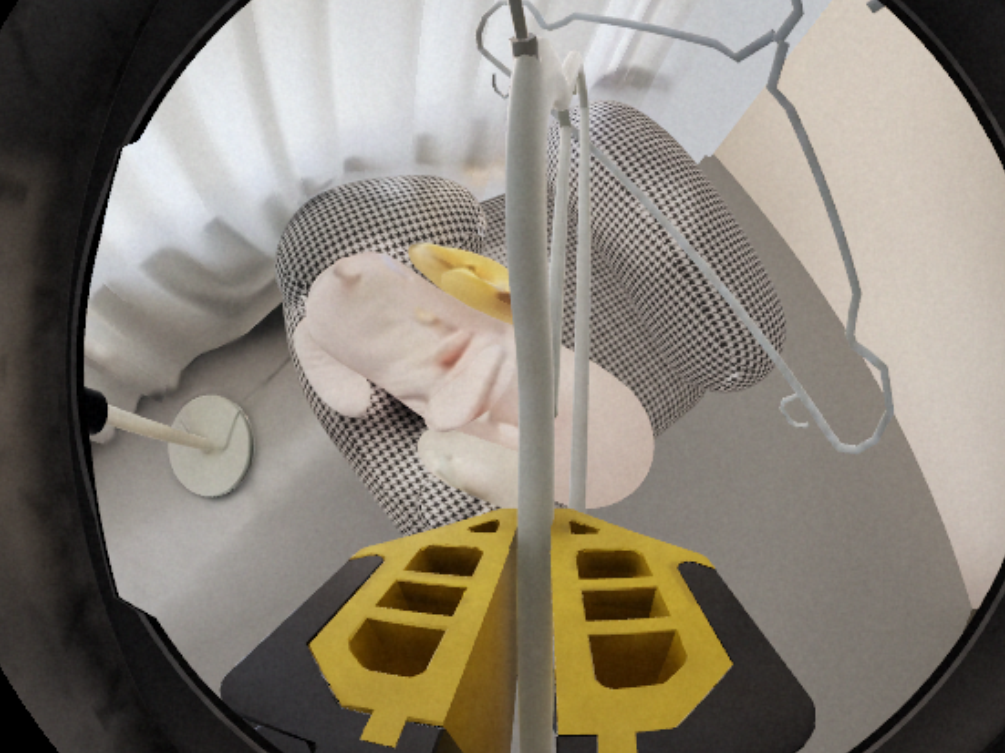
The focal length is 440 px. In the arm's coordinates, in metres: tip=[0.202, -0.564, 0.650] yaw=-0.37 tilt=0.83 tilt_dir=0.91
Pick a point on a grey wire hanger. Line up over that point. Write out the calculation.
Grey wire hanger: at (836, 219)
Where the gripper would land: (442, 514)
Offset right in the picture ≈ 0.148 m
Offset up in the picture ≈ 0.128 m
Picture right, in the arm's axes = (cos(yaw), sin(yaw)) = (cos(-0.37), sin(-0.37)) = (0.932, -0.362)
Picture up, in the arm's axes = (-sin(yaw), cos(yaw)) = (0.362, 0.932)
Move = offset right × picture right + offset up × picture up = 0.148 × (0.932, -0.362) + 0.128 × (0.362, 0.932) = (0.184, 0.066) m
Goal = tip + move = (0.202, -0.564) + (0.184, 0.066) = (0.386, -0.498) m
Length of the move = √(0.184² + 0.066²) = 0.195 m
Lined up to begin with (within 0.02 m)? 0.195 ≥ 0.02, so no
